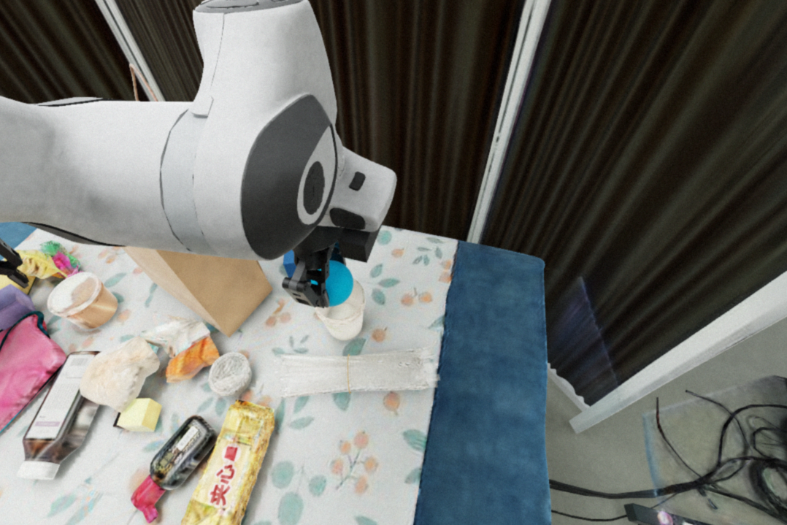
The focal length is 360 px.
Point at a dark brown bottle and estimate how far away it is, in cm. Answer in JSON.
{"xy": [66, 427], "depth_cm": 47.2}
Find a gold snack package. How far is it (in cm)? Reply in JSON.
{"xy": [215, 496], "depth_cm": 40.9}
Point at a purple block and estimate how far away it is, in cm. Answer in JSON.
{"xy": [3, 312], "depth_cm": 60.2}
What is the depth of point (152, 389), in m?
0.536
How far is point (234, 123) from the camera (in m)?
0.188
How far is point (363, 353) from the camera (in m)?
0.543
